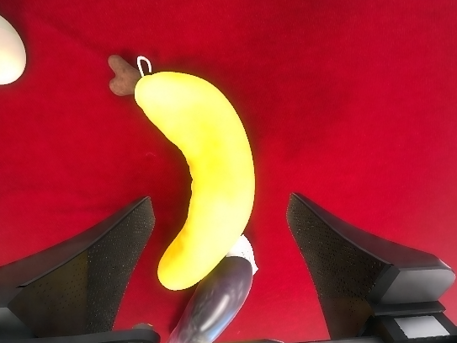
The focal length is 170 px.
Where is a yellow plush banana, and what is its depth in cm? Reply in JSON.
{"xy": [228, 154], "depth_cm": 10.8}
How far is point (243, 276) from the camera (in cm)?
14.6
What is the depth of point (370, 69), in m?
0.15
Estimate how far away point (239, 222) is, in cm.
12.6
